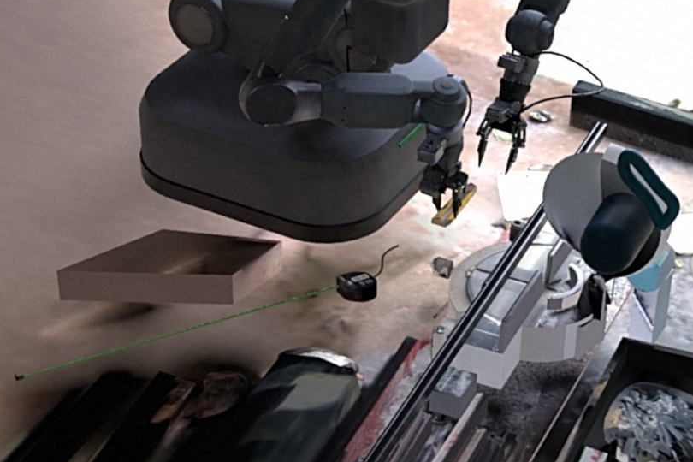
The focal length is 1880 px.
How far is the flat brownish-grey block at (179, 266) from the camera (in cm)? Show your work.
Actual size ~ 43.7 cm
Endpoints: (73, 263), (282, 269)
Size in the image = sqrt((282 - 73)**2 + (269 - 263)**2) = 209 px
Depth = focal length * actual size / size in the image = 1880 * 43.7 / 209 = 393.1 cm
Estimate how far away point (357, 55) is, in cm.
390.4
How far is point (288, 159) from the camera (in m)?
3.91
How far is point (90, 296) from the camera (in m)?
3.90
